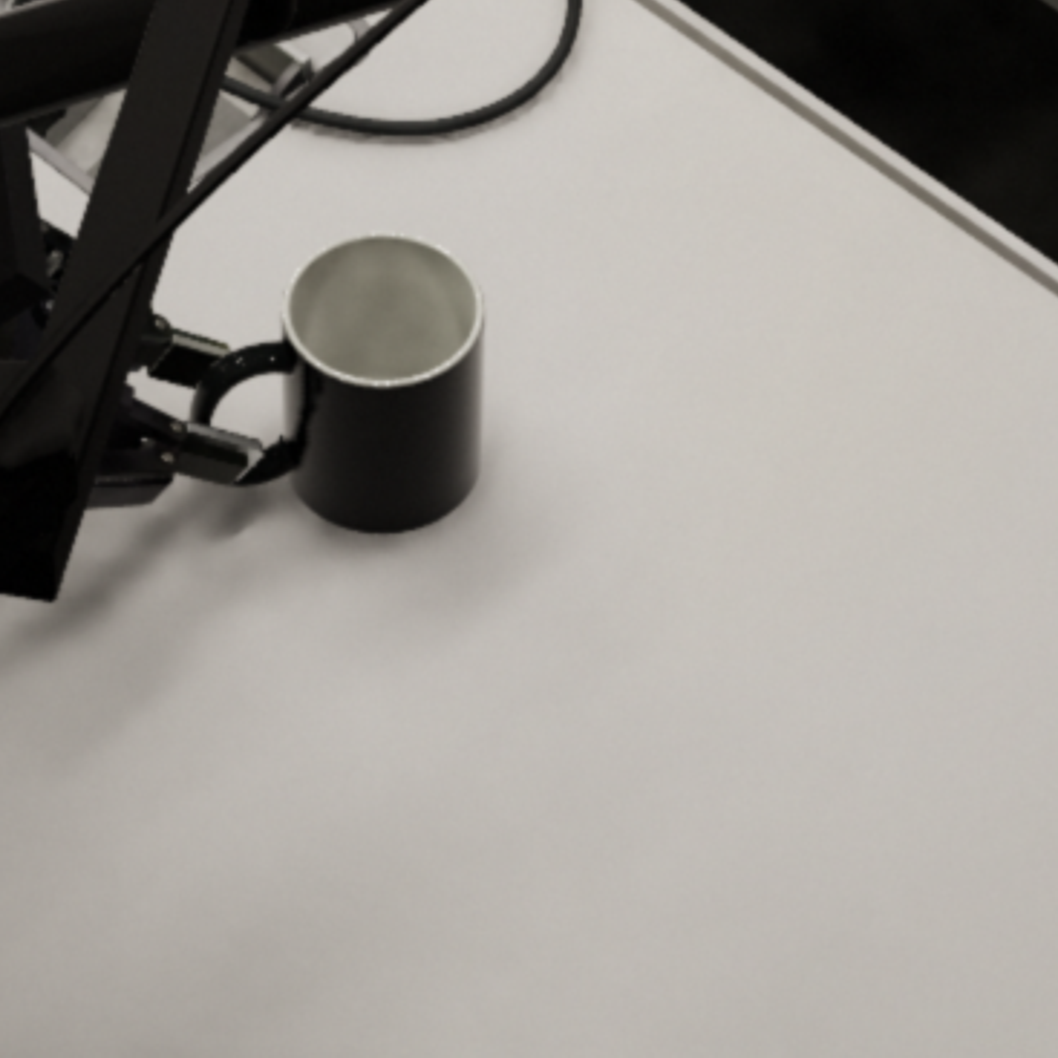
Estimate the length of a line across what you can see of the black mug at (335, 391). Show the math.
Physical span ≈ 11.8 cm
Opposite edges: (335, 239), (335, 524)
Span in the image = 524 - 239 = 285 px
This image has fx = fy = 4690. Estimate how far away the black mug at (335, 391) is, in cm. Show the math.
Depth = focal length × physical span / span in the image = 4690 × 11.8 / 285 = 194.2 cm
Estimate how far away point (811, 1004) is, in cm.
178.4
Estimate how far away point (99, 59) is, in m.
1.325
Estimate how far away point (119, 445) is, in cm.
186.1
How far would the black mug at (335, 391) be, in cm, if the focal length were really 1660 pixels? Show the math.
Depth = focal length × physical span / span in the image = 1660 × 11.8 / 285 = 68.7 cm
